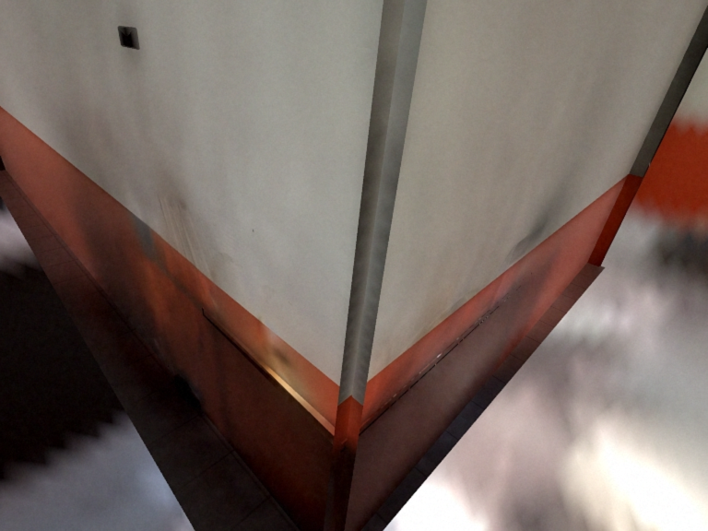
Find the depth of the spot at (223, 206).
1130 mm
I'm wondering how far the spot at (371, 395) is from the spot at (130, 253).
1618 mm
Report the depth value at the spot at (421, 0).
538 mm
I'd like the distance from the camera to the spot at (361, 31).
620 mm
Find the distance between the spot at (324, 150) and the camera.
763 mm
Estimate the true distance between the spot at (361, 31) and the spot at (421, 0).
118 mm
